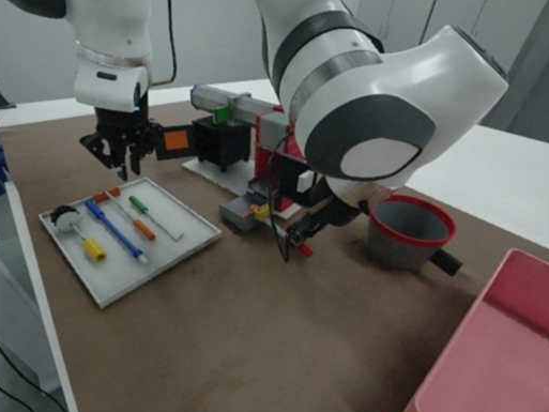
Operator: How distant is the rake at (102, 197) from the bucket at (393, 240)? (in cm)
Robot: 59.8 cm
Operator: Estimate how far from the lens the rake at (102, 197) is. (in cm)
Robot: 57.8 cm
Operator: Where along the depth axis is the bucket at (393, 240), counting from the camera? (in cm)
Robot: 45.4 cm
